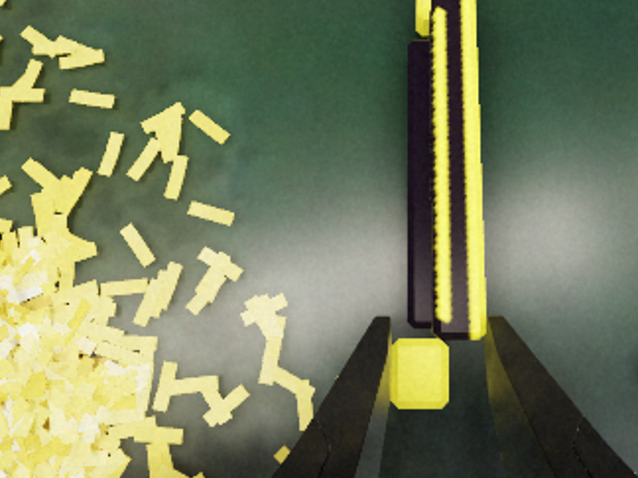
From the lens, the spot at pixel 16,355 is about 147 millimetres away.
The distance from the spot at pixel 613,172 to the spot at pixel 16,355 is 189 millimetres.
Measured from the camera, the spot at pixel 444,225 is 111 millimetres away.
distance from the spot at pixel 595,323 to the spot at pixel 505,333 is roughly 45 millimetres
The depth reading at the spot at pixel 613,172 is 119 millimetres.
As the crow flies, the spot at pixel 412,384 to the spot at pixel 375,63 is 102 millimetres.
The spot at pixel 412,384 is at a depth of 107 millimetres.
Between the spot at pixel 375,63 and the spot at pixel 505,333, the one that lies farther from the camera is the spot at pixel 375,63.
